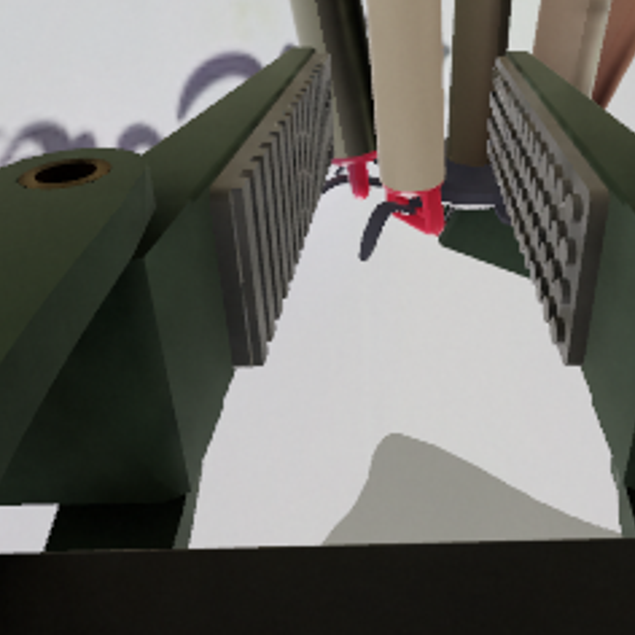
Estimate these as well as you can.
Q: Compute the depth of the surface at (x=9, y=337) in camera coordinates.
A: About 0.030 m
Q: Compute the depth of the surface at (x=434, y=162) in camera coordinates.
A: About 0.166 m
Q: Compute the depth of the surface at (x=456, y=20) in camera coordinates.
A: About 0.162 m
